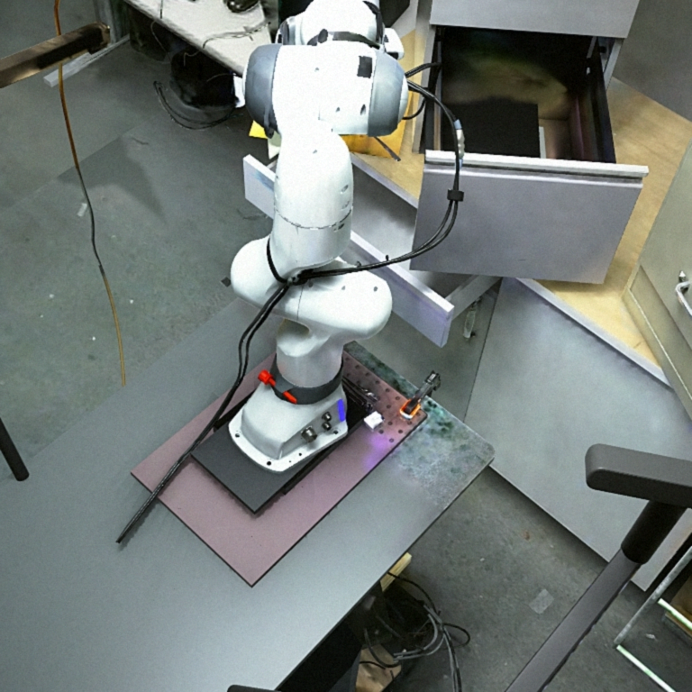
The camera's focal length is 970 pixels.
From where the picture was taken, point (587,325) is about 1.9m away.
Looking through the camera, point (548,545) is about 2.6m away.
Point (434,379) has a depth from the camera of 1.8m.
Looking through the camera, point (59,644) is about 1.5m away.
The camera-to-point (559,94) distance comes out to 2.1m.
